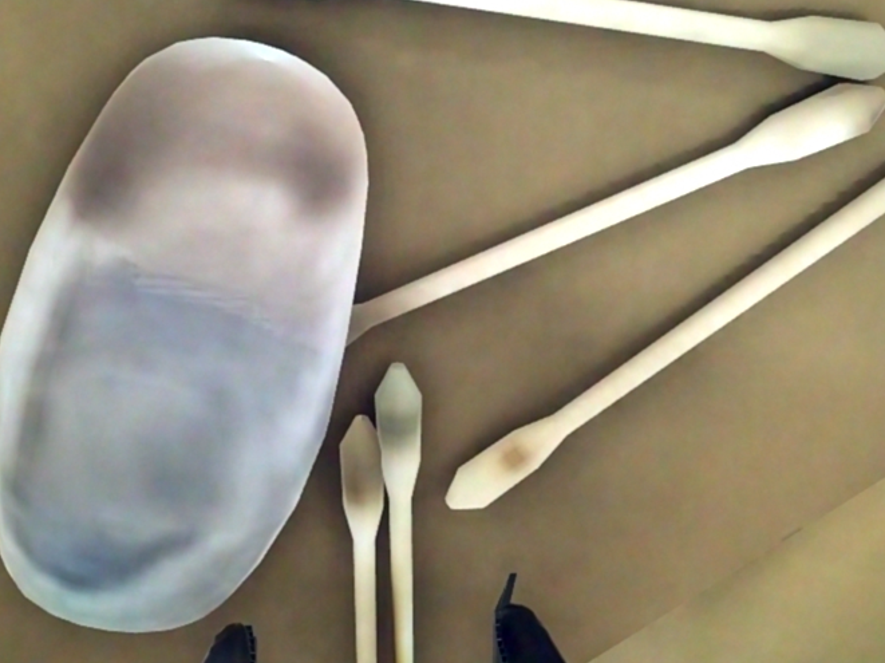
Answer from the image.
What offset, measured in the gripper's frame, separates the fingertips from the surface at (395,587), in millimetres? Write numbers in words.
Answer:
Right by two millimetres, up by four millimetres, forward by five millimetres
Measure how far the surface at (783,247) is from the gripper's fingertips. [millimetres] Write numbers in words.
Answer:
Sixty-two millimetres
Measured only along the gripper's pointing direction, how far away from the fingertips is the surface at (360,86), in millimetres? Write numbers in words.
Answer:
Nine millimetres
Need to align with the surface at (360,86): what's my horizontal and vertical correction, in millimetres? Write numbers in words.
Answer:
Left by one millimetre, up by sixty-three millimetres
